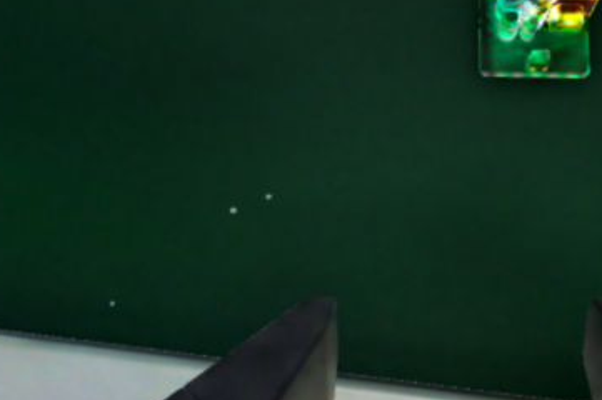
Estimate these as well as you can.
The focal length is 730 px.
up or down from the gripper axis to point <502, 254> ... Down.
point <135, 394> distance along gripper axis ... 1.9 inches.
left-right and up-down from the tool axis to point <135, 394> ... 2.8 inches left; 1.8 inches down.
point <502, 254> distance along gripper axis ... 3.3 inches.
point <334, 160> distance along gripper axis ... 3.8 inches.
